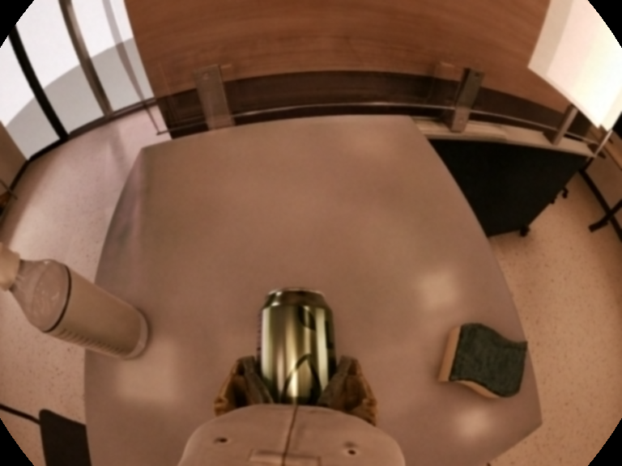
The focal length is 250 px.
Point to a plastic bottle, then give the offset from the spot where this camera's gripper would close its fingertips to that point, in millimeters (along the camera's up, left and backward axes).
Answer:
(76, 305), offset (53, 179, 62)

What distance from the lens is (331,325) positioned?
189 mm

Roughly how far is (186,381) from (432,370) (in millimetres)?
267

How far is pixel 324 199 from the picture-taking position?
347 mm

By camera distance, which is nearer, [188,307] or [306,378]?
[306,378]

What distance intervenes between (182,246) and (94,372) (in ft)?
0.73

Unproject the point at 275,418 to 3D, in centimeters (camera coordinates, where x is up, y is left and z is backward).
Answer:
(-7.3, 1.4, -7.9)

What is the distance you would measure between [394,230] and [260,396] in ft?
0.86

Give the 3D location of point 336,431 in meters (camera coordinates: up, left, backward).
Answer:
(-0.071, -0.009, -0.069)

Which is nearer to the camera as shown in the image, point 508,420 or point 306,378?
point 306,378

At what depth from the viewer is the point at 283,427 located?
72 millimetres

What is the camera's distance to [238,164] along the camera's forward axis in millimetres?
389

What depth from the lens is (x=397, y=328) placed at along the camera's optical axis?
24.9cm

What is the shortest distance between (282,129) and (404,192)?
0.25 metres

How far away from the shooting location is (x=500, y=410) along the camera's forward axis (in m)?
0.18

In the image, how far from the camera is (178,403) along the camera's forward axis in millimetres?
199

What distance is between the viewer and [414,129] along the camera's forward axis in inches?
17.88
